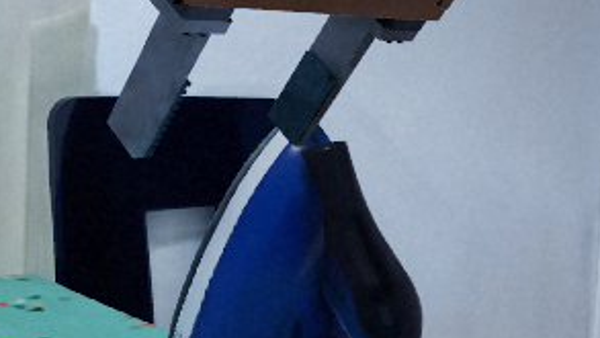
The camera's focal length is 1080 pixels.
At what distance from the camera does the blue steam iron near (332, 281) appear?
0.585 meters

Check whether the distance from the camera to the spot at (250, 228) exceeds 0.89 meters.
no

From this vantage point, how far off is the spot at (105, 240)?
1.370 meters

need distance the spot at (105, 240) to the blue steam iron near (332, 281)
0.829 meters

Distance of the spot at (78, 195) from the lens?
1.337 meters

